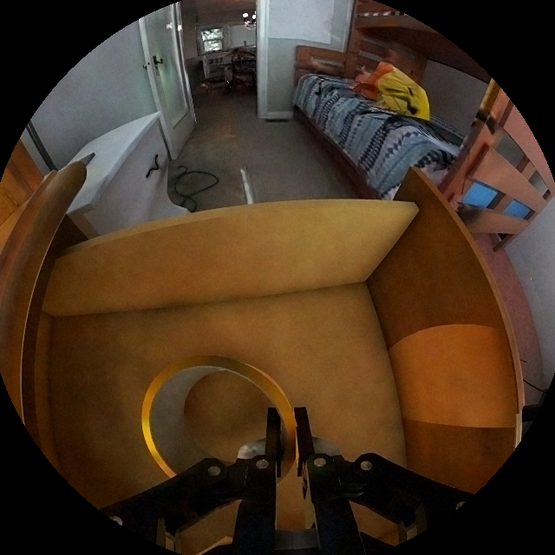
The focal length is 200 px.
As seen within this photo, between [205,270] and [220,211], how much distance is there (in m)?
0.05

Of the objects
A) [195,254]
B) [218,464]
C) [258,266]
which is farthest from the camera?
[258,266]

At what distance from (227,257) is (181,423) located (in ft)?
0.42

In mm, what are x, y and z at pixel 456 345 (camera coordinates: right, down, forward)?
(111, 42, 85)

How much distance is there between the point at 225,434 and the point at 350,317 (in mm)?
154

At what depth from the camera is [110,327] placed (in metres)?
0.16

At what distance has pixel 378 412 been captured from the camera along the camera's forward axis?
0.14 metres

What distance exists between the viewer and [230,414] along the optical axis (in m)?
0.14

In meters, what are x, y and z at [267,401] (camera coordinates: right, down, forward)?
(-0.008, 0.101, 0.144)

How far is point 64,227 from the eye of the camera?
8.8 centimetres

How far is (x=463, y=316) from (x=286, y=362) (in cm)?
13.8

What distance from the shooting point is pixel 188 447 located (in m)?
0.10

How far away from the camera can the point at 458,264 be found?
0.08m

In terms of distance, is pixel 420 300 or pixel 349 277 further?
pixel 349 277

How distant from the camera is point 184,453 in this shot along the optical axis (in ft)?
0.29

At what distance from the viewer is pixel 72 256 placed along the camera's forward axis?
0.09m

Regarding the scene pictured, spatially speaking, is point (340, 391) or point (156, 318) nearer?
point (340, 391)
